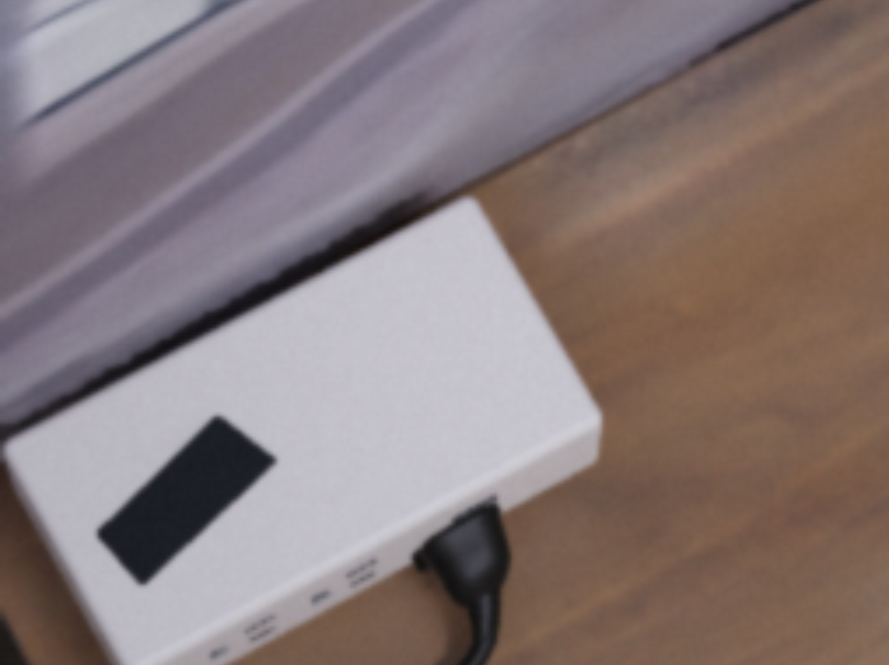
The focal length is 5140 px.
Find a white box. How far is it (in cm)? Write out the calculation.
Position in the image: (302, 418)
Edges: (65, 580), (545, 317)
Span in pixels = √((545 − 65)² + (580 − 317)²) = 547 px
Real span ≈ 14.0 cm
Depth = focal length × real span / span in pixels = 5140 × 14.0 / 547 = 131.6 cm
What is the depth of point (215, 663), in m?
1.337
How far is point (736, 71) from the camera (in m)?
1.412
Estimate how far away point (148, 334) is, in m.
1.331
